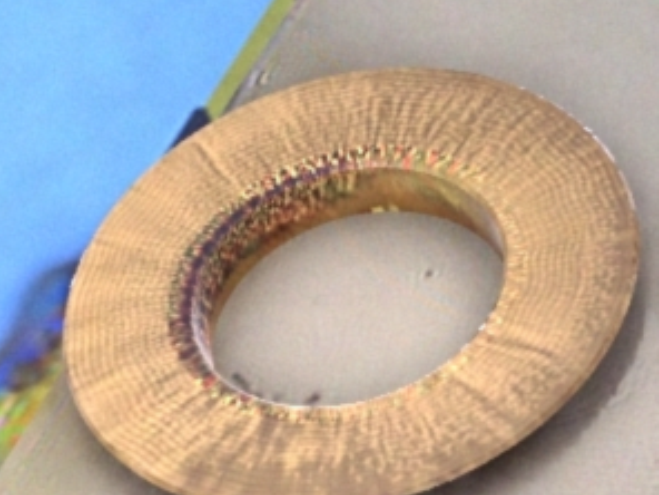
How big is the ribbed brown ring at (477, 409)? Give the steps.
True size ≈ 13.5 cm
Edge pixels: (69, 384), (632, 196)
Size in the image = sqrt((632 - 69)^2 + (384 - 196)^2) = 594 px
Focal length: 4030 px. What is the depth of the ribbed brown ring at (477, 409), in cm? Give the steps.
Distance = focal length * true size / size in the image = 4030 * 13.5 / 594 = 91.6 cm
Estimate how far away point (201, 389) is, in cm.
91.0
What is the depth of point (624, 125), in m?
0.949
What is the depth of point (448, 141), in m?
0.938
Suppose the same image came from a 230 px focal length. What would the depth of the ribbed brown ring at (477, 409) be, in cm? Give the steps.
Distance = focal length * true size / size in the image = 230 * 13.5 / 594 = 5.2 cm
